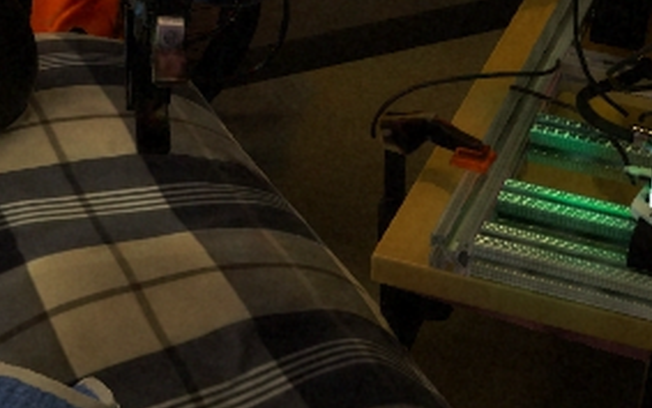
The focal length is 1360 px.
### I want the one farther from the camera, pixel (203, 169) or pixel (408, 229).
pixel (203, 169)

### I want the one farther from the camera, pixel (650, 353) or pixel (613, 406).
pixel (613, 406)

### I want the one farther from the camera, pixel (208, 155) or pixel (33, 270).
pixel (208, 155)

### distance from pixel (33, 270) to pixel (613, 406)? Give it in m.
approximately 1.12 m

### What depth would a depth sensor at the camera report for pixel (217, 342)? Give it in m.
approximately 1.19 m

